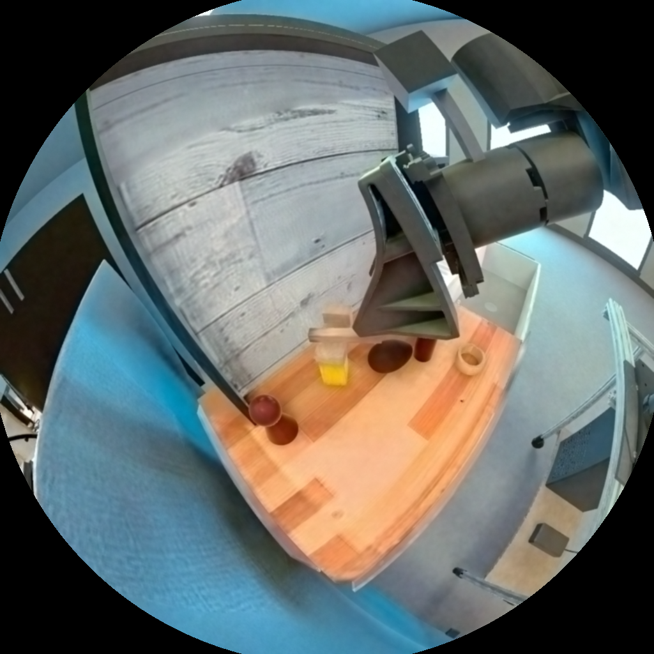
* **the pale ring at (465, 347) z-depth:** 0.268m.
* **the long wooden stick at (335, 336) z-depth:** 0.219m.
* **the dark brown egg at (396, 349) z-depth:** 0.256m.
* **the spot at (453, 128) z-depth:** 0.085m.
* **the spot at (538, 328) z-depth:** 0.891m.
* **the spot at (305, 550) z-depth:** 0.147m.
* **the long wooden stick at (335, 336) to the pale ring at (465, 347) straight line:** 0.181m.
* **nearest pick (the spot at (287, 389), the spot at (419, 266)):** The spot at (419, 266).
